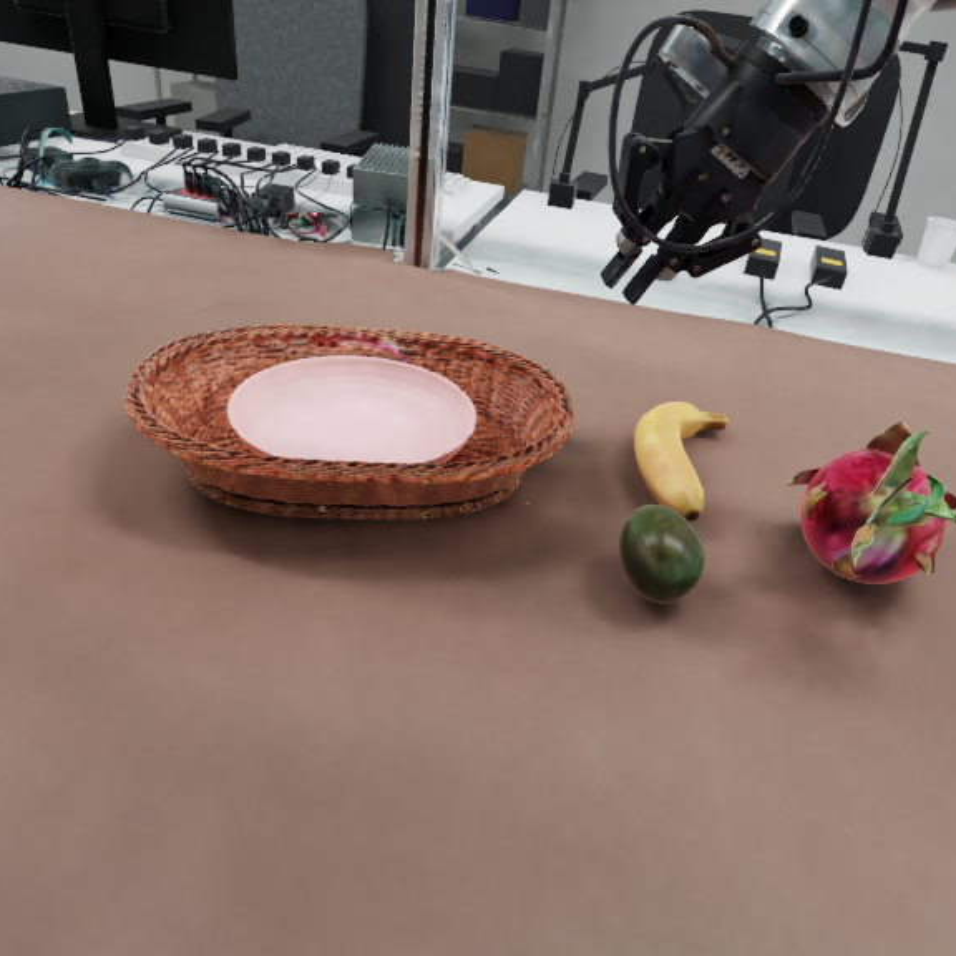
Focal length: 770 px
Question: Before I do anything, I need to know how wide the green avocado is. I need it in m.
Answer: about 0.067 metres

Question: Identify the one closer to the camera: the pink dragon fruit or the translucent cup.
Answer: the pink dragon fruit

